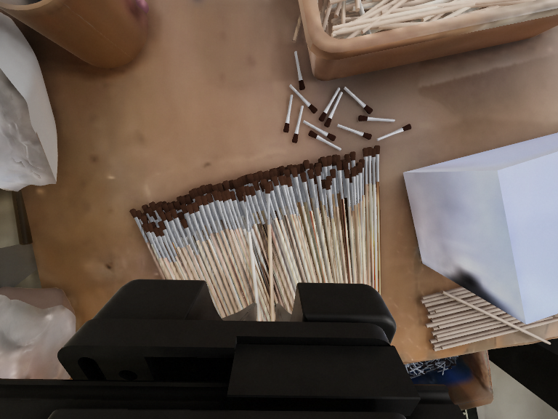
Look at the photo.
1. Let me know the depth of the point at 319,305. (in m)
Approx. 0.044 metres
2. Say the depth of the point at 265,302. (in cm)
Approx. 21.6 centimetres
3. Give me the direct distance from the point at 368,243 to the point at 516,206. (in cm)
Approx. 12.0 centimetres
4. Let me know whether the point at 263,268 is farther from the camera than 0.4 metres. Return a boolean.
False
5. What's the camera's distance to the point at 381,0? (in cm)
Approx. 20.0 centimetres
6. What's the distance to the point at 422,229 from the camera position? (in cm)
Approx. 22.6 centimetres
